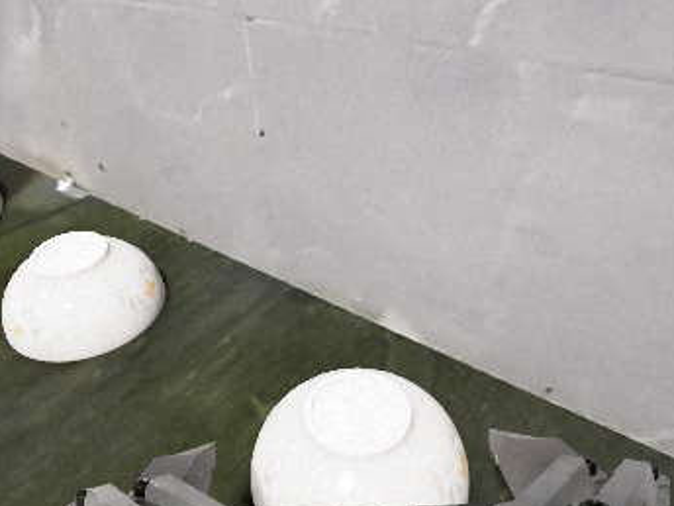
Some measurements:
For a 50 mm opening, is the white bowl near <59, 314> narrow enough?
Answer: No
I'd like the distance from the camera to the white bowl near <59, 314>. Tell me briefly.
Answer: Maybe 309 mm.
